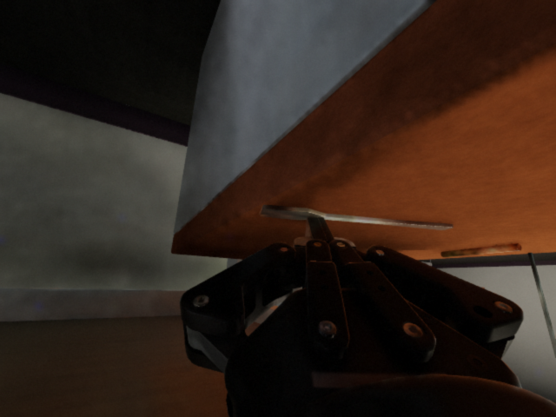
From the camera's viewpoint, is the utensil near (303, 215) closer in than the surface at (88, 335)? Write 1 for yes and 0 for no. 1
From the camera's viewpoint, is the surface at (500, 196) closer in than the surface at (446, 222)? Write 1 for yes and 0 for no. 1
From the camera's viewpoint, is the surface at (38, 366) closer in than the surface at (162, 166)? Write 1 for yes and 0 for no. 1
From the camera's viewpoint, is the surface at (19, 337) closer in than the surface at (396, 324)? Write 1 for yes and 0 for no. 0
